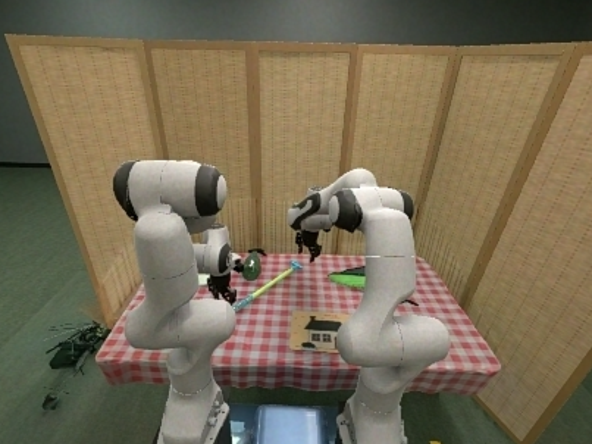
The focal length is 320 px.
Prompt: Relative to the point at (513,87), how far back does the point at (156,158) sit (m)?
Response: Something like 0.40 m.

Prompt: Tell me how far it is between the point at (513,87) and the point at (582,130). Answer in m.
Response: Best guess: 0.32 m.

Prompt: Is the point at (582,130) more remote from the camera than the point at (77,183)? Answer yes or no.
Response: no

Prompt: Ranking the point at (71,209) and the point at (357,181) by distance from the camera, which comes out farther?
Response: The point at (71,209), it's more distant.

